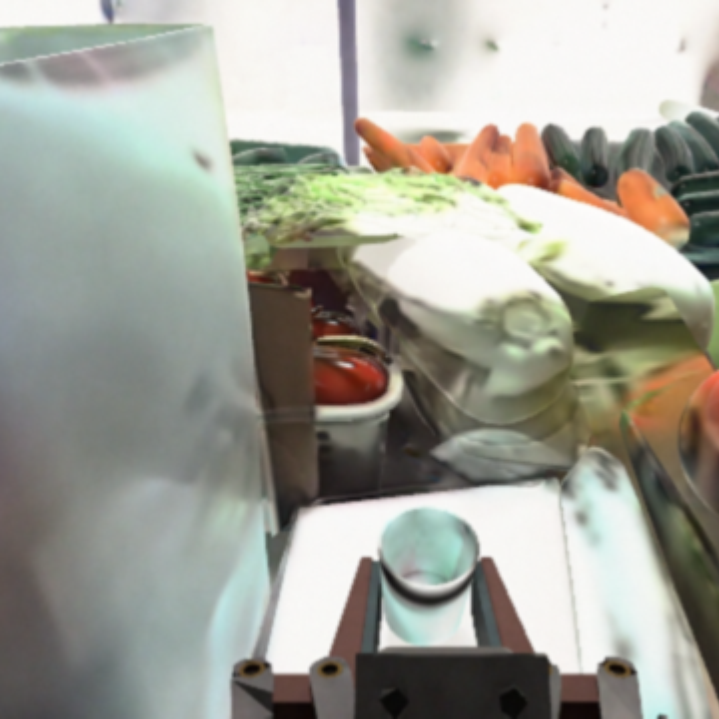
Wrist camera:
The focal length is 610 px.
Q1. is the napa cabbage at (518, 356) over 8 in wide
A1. no

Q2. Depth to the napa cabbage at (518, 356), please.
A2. That's 11.1 in.

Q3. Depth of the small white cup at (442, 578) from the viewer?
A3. Roughly 9.0 in from the viewpoint.

